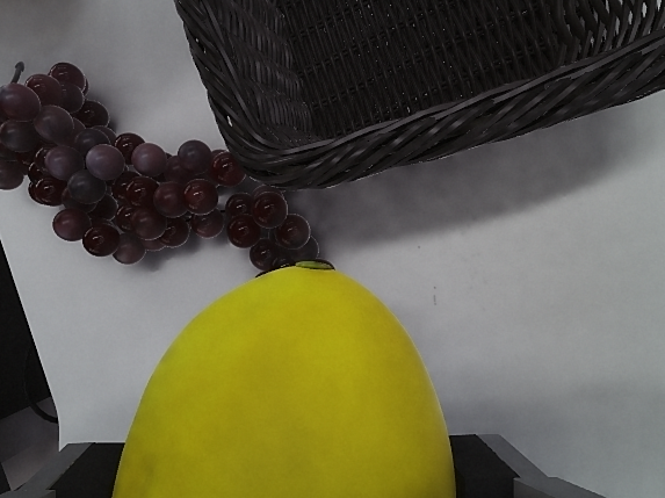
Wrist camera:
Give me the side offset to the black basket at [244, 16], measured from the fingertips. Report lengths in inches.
0.7 inches to the left
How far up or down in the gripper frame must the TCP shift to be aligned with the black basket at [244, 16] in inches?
6.0 inches up
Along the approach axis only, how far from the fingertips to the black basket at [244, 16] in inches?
3.5 inches
